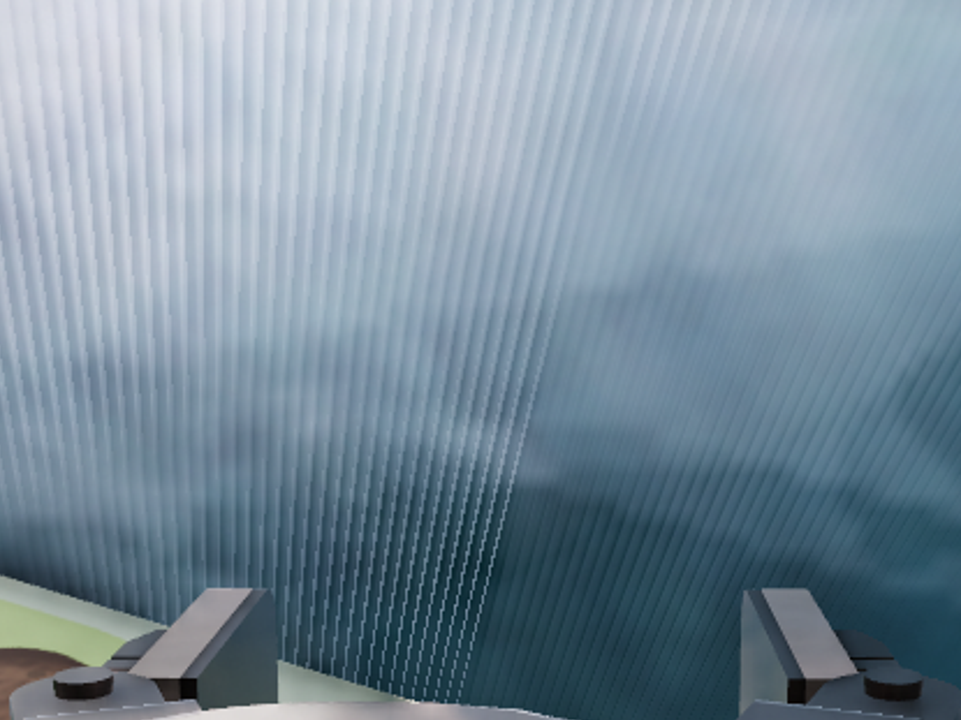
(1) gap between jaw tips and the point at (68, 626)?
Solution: 0.077m.
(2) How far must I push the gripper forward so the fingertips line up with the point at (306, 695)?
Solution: 0.039m.
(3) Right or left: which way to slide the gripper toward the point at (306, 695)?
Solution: Left.
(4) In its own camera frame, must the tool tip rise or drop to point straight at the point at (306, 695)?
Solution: Down.
